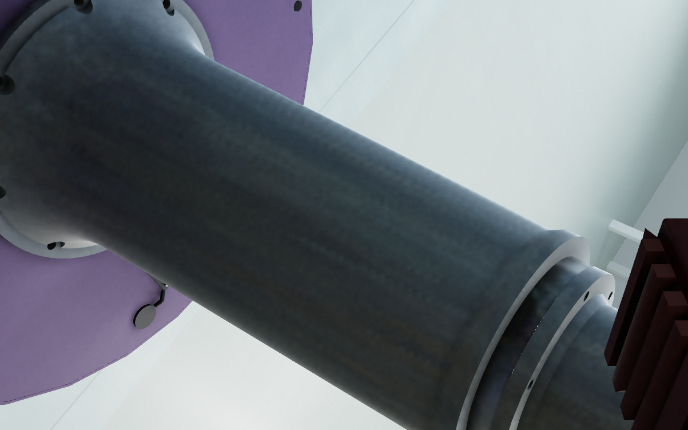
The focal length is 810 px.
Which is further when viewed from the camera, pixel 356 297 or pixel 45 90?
pixel 45 90

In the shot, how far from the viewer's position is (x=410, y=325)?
456 millimetres

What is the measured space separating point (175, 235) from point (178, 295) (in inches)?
14.05

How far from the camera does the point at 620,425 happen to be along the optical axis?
0.421 m

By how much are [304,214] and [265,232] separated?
28mm

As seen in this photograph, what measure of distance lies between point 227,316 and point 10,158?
21.4 cm

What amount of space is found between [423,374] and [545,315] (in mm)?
75

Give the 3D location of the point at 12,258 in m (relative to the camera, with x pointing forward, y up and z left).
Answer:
(0.688, -0.037, 0.281)

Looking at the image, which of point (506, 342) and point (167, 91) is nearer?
point (506, 342)

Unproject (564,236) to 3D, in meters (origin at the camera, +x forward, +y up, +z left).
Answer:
(0.472, -0.012, -0.128)

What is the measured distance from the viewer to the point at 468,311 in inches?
17.47

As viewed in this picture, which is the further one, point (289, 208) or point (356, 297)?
point (289, 208)

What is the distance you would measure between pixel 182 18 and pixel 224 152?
0.223 metres

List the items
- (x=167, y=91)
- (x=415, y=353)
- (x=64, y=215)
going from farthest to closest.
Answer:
(x=64, y=215) > (x=167, y=91) > (x=415, y=353)

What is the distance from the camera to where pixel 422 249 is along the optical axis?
0.467 meters

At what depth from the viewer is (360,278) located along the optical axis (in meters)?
0.473

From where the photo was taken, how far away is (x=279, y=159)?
524mm

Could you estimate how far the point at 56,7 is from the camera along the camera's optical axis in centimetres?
61.0

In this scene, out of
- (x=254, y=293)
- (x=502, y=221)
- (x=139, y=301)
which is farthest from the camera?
(x=139, y=301)

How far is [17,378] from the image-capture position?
750 mm

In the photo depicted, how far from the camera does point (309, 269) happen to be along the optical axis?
0.489 meters

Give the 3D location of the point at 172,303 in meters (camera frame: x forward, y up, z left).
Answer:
(0.886, -0.097, 0.187)
